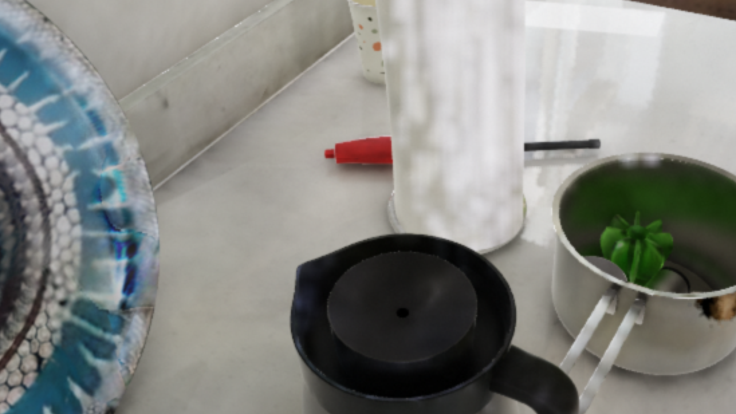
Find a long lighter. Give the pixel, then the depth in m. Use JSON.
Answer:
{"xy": [354, 150], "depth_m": 0.862}

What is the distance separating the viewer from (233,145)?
92.3 centimetres

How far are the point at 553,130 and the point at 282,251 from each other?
0.34m

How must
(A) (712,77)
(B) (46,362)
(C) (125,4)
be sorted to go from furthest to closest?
(A) (712,77)
(C) (125,4)
(B) (46,362)

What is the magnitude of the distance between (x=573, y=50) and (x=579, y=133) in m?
0.19

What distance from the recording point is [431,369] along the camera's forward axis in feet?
1.47

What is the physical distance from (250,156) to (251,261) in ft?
0.57

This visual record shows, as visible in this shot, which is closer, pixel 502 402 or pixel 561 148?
pixel 502 402

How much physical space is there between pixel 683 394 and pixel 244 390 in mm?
345

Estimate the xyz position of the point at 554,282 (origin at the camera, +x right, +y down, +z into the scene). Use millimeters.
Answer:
(155, 63, 669)

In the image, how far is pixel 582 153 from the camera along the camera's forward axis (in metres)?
0.86

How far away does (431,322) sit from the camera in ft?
1.53

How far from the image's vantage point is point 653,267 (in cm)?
68.6

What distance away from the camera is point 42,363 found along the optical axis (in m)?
0.61

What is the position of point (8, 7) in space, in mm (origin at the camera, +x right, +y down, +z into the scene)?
(-272, -151, 615)

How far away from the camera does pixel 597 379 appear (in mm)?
503

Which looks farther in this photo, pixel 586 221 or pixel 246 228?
pixel 246 228

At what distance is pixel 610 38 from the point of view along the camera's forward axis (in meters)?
1.05
